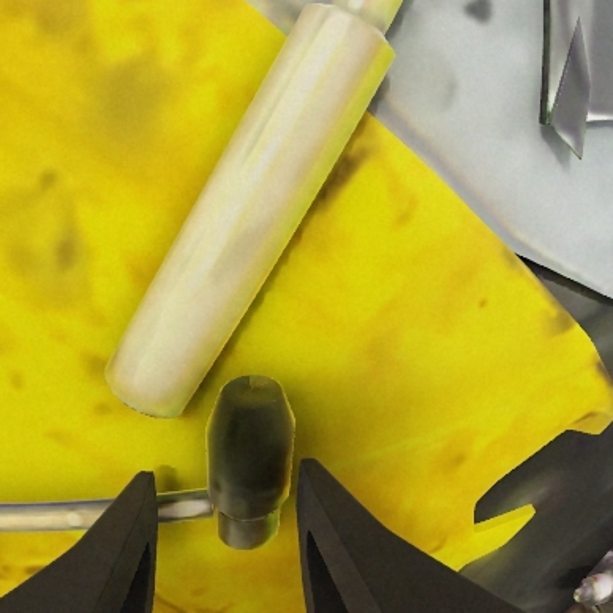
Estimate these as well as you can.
please estimate depth for the cream rod @ (x=160, y=373)
(Unit: cm)
The depth is 9.5 centimeters.
What depth would a depth sensor at the camera report for the grey sandpaper square @ (x=601, y=27), in cm?
I'd say 9.2 centimeters.
Is the distance from the camera to point (x=228, y=240) smaller than the distance from the camera to point (x=440, y=440)? Answer yes or no.
Yes.
Identify the one closer to the camera: point (x=264, y=32) or point (x=16, y=417).
Point (x=264, y=32) is nearer the lens.
What is the true 3D distance from the grey sandpaper square @ (x=601, y=27) to the cream rod @ (x=160, y=373), in cm?
That's roughly 10.8 centimeters.
Please compare point (x=493, y=10) and point (x=400, y=492) and say which is nearer to the camera.
Point (x=493, y=10) is the nearer one.
Depth estimate for point (x=315, y=340), please. (Unit: cm)
11.2 centimeters, roughly.
